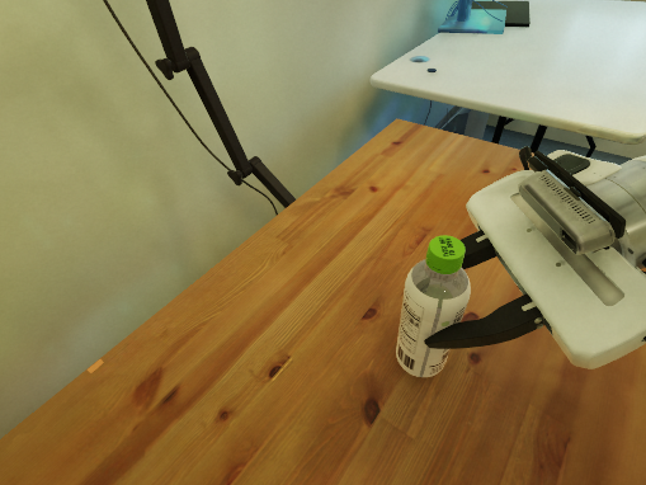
far object the spot at pixel <32, 465> vs the monitor seen at <466, 17>: monitor seen at <466, 17>
Euclidean distance the white water bottle seen at <427, 301> to the monitor seen at <466, 17> (centimeters): 153
the white water bottle seen at <427, 301> distance from lens (centimeters): 29
camera-to-spot at pixel <185, 367> distance (centimeters): 46
farther from lens, the spot at pixel <300, 274> or the spot at pixel <243, 413>: spot at pixel <300, 274>
